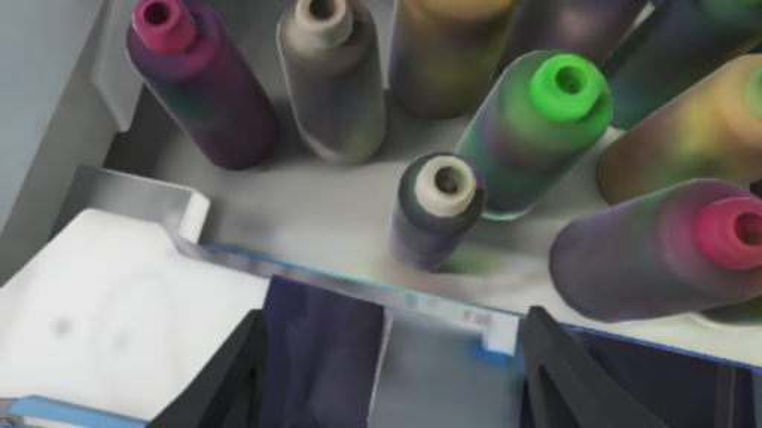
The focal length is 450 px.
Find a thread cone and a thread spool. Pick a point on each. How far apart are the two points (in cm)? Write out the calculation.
Thread cone: at (674, 244), depth ~ 19.0 cm
Thread spool: at (188, 40), depth ~ 20.6 cm
Offset across the image ~ 23.1 cm
Depth offset = 20.6 - 19.0 = 1.6 cm
Distance = sqrt(offset across the image**2 + depth offset**2) = sqrt(23.1**2 + 1.6**2) = 23.2 cm
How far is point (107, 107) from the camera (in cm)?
30.1
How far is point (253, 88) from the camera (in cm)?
25.8
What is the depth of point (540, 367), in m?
0.117
